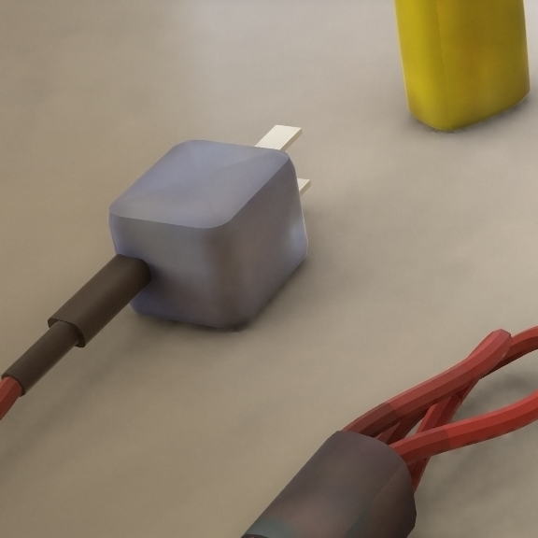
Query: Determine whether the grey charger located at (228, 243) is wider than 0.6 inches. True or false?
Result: True
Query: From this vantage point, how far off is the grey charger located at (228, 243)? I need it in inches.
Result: About 12.8 inches
